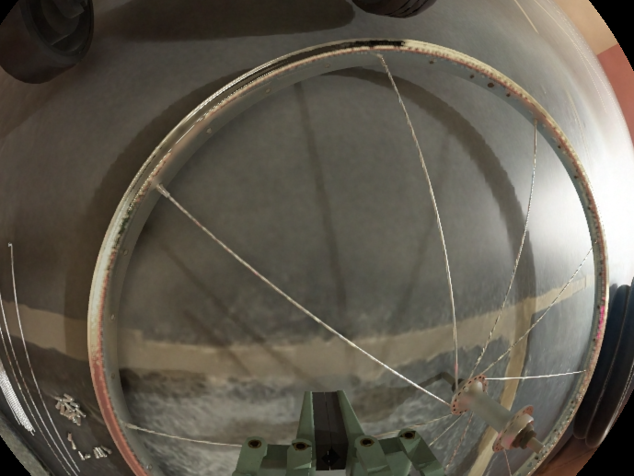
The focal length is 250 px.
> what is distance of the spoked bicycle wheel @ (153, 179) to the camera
That's 13.8 centimeters.
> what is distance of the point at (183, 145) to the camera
That's 14.4 centimeters.
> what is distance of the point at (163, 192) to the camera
That's 14.8 centimeters.
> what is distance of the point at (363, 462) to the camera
That's 7.1 centimeters.
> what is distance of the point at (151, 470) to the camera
That's 12.6 centimeters.
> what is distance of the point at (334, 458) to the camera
That's 9.2 centimeters.
